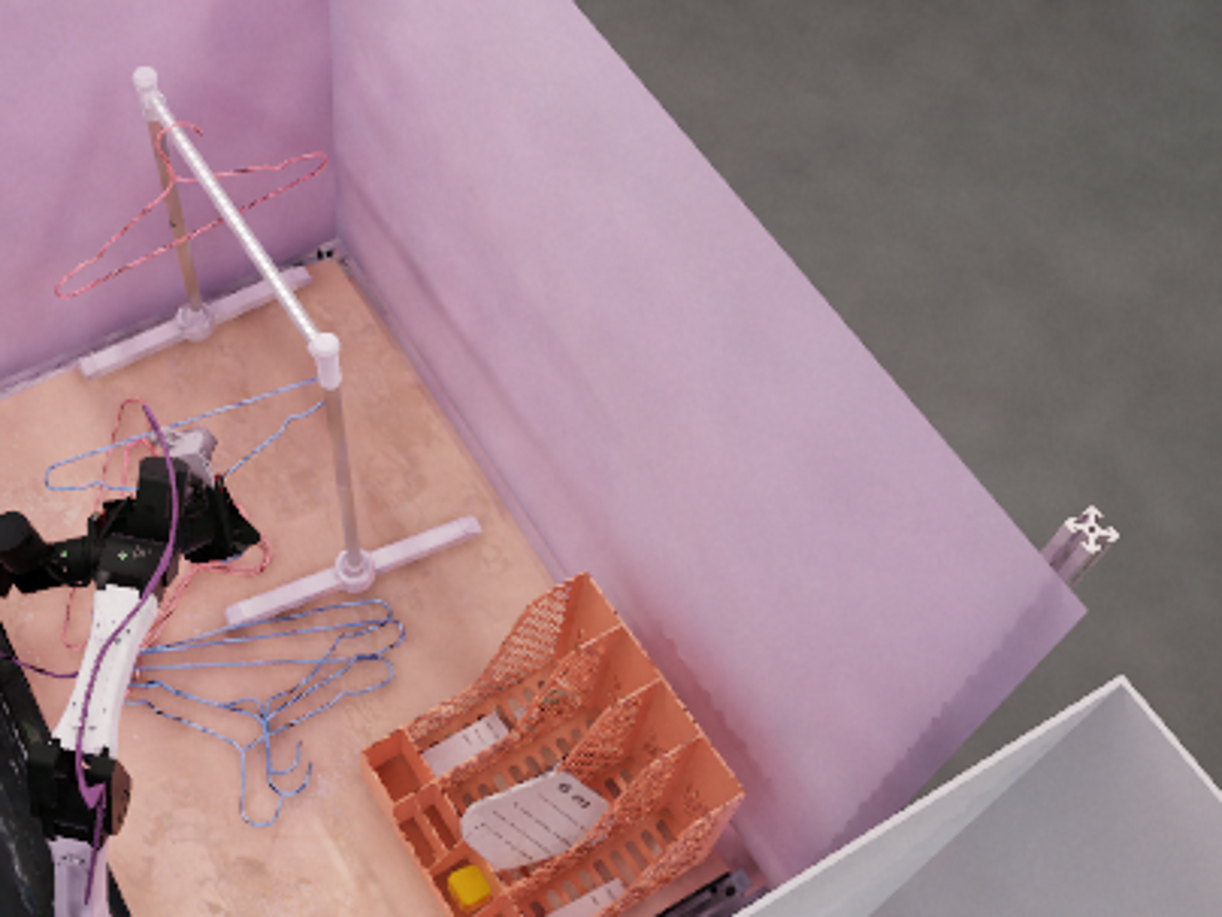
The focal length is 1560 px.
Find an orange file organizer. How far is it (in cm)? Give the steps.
Position in the image: (421, 797)
Endpoints: (478, 680), (629, 907)
Size in pixels = √((629 − 478)² + (907 − 680)²) = 273 px
Real size ≈ 33.8 cm
Distance = focal length × real size / size in pixels = 1560 × 33.8 / 273 = 193.1 cm
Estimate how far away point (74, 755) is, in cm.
161.3
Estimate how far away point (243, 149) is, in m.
2.283
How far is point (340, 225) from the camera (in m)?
2.534
